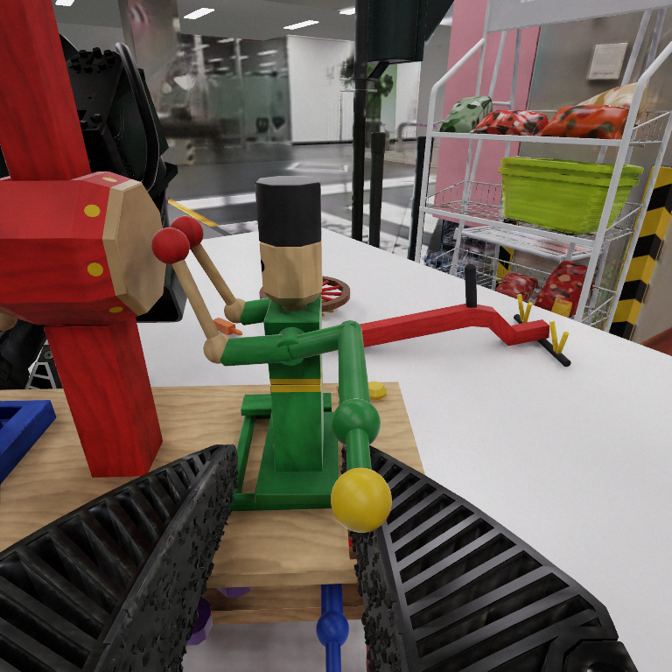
Determine the left-right offset of the wheel @ (344, 297) from the fingertips. Give it in cm. Return JSON. Positive means right.
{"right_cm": 1.9}
Hey, is the red bent bar @ (392, 331) within 49 centimetres of your fingertips right now? Return JSON.
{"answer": true}
Is the gripper more to the left than the surface at (557, 530) is? Return JSON.
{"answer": true}
Would you say the green drummer @ (287, 236) is less than 3 centimetres from the gripper's fingertips? Return JSON.
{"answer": false}
